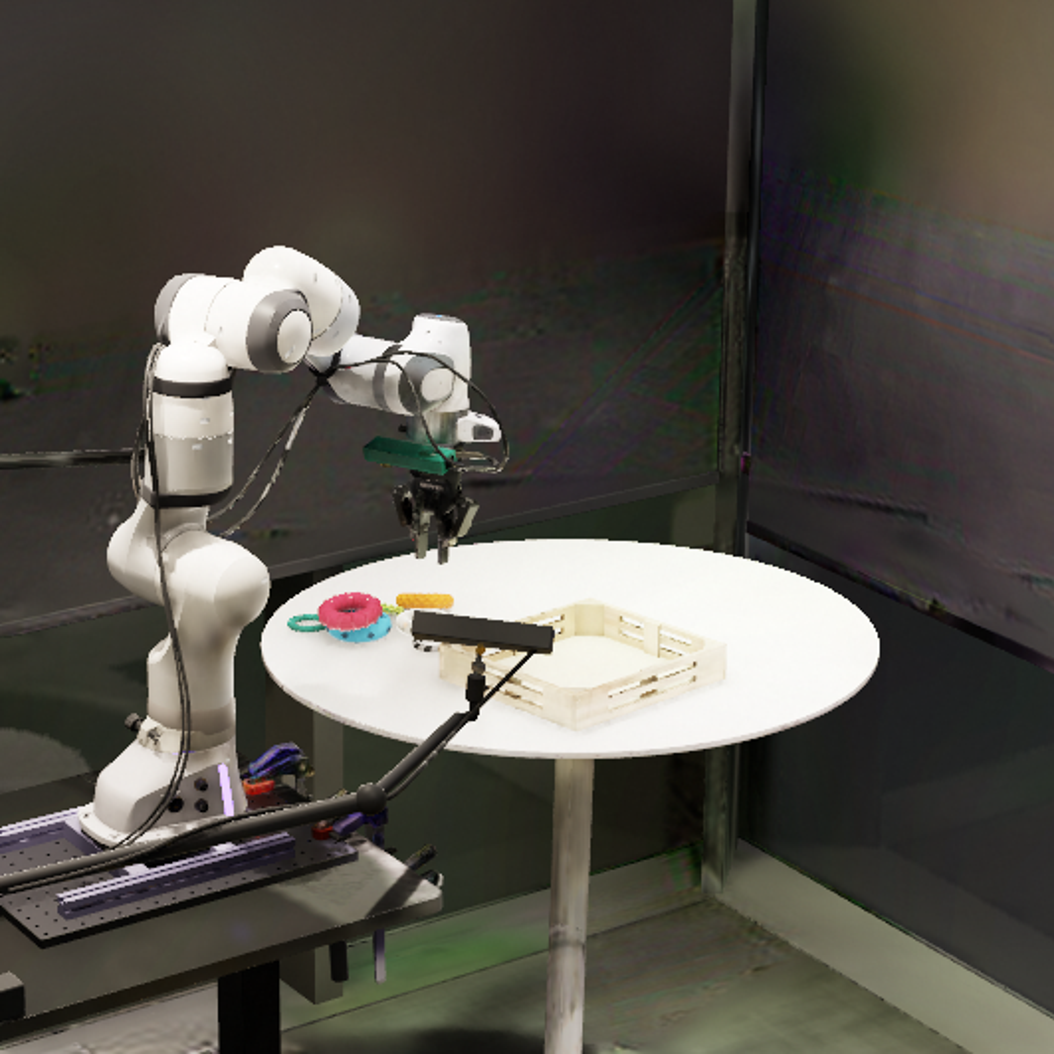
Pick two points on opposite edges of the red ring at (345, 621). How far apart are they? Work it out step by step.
Physical size ≈ 9.6 cm
Edges: (317, 615), (381, 607)
Size in pixels = √((381 - 317)² + (615 - 607)²) = 64 px
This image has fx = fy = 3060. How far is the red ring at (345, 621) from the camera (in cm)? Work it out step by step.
Depth = focal length · physical size / size in pixels = 3060 · 9.6 / 64 = 459.0 cm
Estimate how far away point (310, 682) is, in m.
4.37
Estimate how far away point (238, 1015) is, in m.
4.14
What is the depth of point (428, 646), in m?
4.49
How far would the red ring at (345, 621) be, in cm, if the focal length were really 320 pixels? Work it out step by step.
Depth = focal length · physical size / size in pixels = 320 · 9.6 / 64 = 48.0 cm
